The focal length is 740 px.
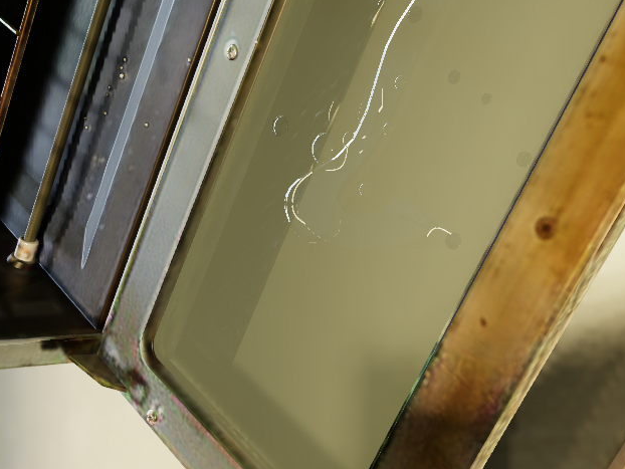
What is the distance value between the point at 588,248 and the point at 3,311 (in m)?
0.27

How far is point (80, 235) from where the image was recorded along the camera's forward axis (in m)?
0.40

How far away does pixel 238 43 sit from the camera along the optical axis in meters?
0.32

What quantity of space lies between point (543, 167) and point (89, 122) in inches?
10.15

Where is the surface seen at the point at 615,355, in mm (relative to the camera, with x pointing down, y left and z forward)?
(46, -115, 279)

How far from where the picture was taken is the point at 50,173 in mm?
393

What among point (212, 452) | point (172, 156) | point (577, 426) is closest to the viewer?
point (577, 426)

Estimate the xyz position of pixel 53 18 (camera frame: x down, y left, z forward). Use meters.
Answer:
(-0.124, 0.149, 0.427)

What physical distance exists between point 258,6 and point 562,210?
0.521 ft

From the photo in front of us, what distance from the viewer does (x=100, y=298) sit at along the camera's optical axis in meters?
0.38

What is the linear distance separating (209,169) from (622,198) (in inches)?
7.04

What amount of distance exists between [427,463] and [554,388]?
7.3cm

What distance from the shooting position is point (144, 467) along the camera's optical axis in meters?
0.47

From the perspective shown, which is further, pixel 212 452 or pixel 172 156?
pixel 172 156

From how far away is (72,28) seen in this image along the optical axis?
41.3cm

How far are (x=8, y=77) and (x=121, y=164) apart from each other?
86mm

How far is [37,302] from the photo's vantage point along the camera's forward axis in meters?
0.38

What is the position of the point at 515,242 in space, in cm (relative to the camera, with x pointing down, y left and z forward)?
(0.3, -6.5, 23.4)

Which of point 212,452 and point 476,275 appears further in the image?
point 212,452

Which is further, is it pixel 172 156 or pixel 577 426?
pixel 172 156

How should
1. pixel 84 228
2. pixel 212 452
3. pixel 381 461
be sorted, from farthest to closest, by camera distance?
pixel 84 228
pixel 212 452
pixel 381 461

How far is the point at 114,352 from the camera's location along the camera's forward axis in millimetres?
367

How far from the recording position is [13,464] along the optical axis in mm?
574
